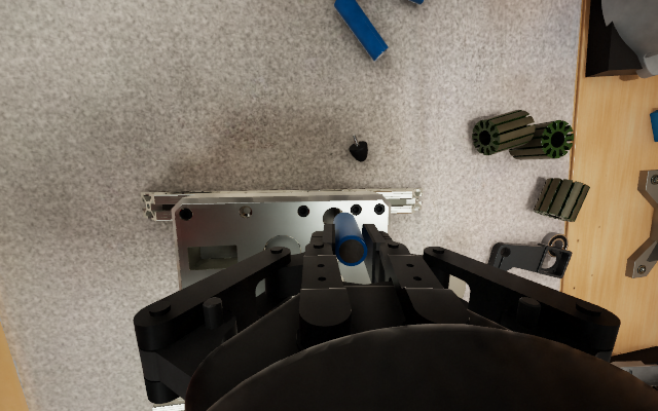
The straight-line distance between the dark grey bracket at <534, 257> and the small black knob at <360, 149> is 25.8cm.
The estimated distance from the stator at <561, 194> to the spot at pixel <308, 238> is 29.1cm.
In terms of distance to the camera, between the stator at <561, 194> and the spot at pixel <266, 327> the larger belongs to the stator at <561, 194>.
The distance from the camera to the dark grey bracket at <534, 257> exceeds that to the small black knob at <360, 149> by 5.5cm.
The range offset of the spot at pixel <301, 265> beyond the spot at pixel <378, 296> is 3.1cm.
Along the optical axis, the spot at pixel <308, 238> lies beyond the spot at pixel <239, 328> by 12.8cm.
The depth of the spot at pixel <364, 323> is 6.5cm.
